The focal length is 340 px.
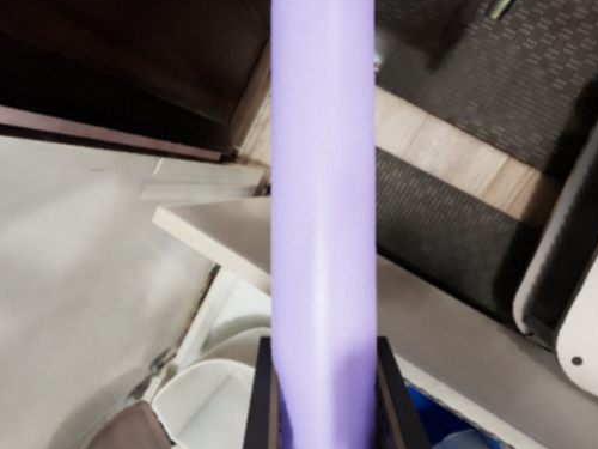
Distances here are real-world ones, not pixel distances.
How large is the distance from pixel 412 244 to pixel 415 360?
1.651 ft

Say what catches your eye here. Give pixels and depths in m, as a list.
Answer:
- purple cylinder (327,60): 0.092 m

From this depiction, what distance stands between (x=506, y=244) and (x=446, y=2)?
506 mm

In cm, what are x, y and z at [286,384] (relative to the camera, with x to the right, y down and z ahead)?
(-0.4, 4.5, 9.5)

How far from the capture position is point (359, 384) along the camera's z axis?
0.308ft

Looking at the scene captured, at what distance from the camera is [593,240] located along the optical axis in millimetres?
555

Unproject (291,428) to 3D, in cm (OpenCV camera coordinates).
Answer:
(-0.3, 5.7, 9.4)

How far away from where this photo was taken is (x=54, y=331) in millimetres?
318

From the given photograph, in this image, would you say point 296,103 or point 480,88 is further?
point 480,88

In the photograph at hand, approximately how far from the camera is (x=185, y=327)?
734mm

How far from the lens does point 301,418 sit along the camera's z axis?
92mm

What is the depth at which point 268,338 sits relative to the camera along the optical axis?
0.357ft

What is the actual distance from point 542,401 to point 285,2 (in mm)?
420

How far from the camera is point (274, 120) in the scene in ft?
0.33

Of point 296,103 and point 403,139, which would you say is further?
point 403,139

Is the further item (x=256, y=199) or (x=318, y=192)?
(x=256, y=199)

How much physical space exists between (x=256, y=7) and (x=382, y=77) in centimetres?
32.5

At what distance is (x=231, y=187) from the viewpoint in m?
0.56
